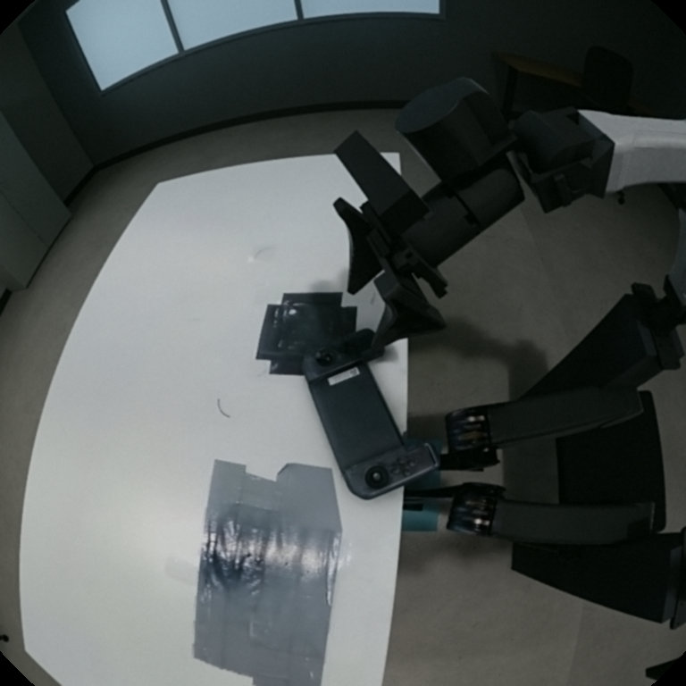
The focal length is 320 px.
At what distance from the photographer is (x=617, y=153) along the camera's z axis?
0.14m

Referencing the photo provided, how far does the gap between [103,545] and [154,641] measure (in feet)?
0.59

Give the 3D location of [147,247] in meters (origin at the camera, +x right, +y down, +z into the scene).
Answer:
(-0.483, -0.236, 0.661)

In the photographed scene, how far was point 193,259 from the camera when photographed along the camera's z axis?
610 mm

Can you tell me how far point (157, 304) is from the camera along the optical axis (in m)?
0.56

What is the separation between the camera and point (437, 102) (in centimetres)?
16.5

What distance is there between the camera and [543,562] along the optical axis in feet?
2.10

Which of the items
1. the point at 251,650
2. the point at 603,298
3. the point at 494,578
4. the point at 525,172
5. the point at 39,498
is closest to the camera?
the point at 525,172

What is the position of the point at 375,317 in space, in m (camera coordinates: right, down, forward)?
(0.051, -0.040, 0.492)

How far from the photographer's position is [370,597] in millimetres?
305

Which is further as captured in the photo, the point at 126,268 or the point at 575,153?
the point at 126,268

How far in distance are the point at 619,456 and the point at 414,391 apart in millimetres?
784

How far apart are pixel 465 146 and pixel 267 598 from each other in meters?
0.51

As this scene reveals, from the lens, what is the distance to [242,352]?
488 millimetres

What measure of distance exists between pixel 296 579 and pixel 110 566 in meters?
0.33

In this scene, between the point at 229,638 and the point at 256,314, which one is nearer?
the point at 229,638

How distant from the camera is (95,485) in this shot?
396mm
